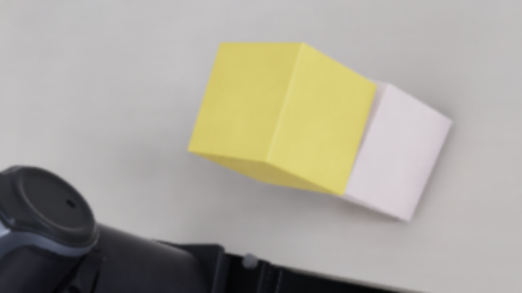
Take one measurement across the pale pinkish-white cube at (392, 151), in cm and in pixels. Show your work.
Real size ≈ 6.1 cm
Edge pixels: (372, 209), (412, 97)
Size in pixels = √((412 - 372)² + (209 - 97)²) = 119 px
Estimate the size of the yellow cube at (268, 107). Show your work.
Real size ≈ 8.3 cm
Edge pixels: (206, 88), (362, 136)
Size in pixels = √((362 - 206)² + (136 - 88)²) = 163 px
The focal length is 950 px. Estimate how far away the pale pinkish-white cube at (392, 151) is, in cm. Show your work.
Distance = focal length · real size / size in pixels = 950 · 6.1 / 119 = 48.7 cm
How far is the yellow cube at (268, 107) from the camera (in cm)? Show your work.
Distance = focal length · real size / size in pixels = 950 · 8.3 / 163 = 48.4 cm
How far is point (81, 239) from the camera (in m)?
0.499
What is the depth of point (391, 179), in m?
0.506
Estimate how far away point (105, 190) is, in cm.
75.2
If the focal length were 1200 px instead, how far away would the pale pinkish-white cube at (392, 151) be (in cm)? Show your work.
Distance = focal length · real size / size in pixels = 1200 · 6.1 / 119 = 61.5 cm
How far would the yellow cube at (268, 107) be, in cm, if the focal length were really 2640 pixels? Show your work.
Distance = focal length · real size / size in pixels = 2640 · 8.3 / 163 = 134.4 cm
